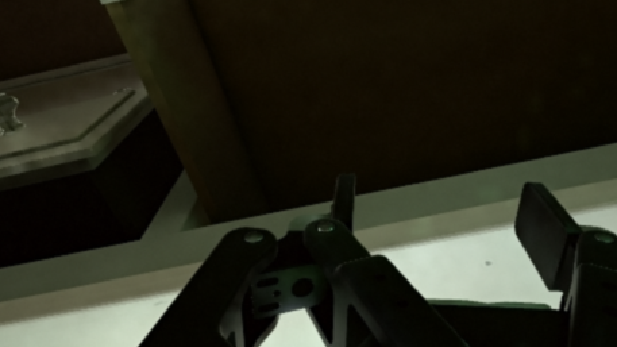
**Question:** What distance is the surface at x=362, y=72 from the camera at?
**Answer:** about 17.5 inches

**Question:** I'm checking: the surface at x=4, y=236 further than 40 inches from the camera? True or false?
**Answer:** false

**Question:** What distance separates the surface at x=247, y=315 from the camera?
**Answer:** about 4.8 inches

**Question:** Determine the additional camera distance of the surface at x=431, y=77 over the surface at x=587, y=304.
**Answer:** about 14.1 inches

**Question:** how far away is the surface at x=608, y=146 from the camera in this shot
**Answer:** about 12.1 inches

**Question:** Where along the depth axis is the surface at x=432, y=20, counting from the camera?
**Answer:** about 16.3 inches

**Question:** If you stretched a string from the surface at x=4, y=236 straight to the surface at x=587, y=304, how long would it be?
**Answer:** about 24.9 inches

